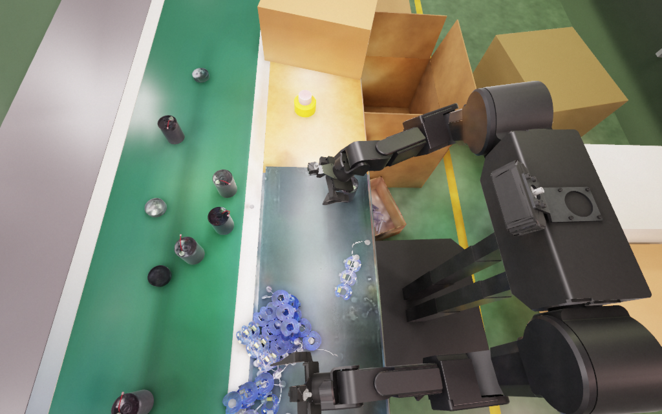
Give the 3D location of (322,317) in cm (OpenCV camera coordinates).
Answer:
(-2.3, 31.0, 90.5)

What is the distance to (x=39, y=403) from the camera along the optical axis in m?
0.777

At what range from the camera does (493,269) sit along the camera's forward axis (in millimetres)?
1800

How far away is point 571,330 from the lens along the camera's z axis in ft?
1.311

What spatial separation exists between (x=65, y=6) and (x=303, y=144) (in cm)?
116.9

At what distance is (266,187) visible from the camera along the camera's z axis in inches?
41.64

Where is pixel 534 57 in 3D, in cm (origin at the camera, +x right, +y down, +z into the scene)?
(121.8, -89.0, 193.3)

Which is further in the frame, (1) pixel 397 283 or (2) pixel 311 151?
(1) pixel 397 283

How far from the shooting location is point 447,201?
1953 millimetres

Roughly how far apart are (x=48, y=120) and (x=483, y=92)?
133.7cm

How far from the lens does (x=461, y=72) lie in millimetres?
1558

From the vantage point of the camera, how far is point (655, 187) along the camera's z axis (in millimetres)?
1435

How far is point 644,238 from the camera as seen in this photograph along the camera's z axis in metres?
1.463

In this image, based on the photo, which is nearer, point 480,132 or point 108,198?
point 480,132

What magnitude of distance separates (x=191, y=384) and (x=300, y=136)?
2.675 ft

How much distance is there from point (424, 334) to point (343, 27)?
1.248 meters

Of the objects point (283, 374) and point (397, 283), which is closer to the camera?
point (283, 374)
